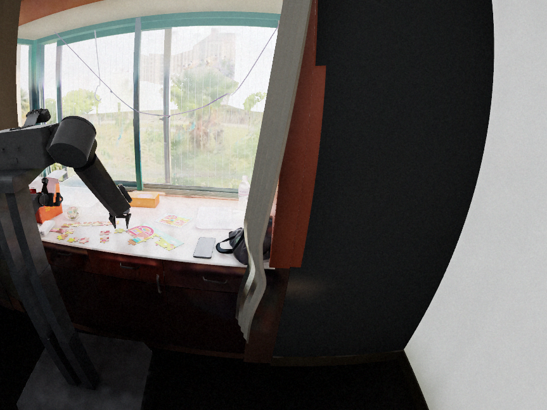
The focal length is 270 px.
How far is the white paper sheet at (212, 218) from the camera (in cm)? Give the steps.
True size ≈ 19.5 cm
Opposite edges: (197, 218), (231, 218)
Size in pixels = 231 − 197 = 34 px
Distance from the camera = focal length × true size / size in pixels = 270 × 19.5 / 34 = 154.9 cm
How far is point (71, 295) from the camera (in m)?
1.365
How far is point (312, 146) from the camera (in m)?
0.953
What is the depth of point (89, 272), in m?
1.281
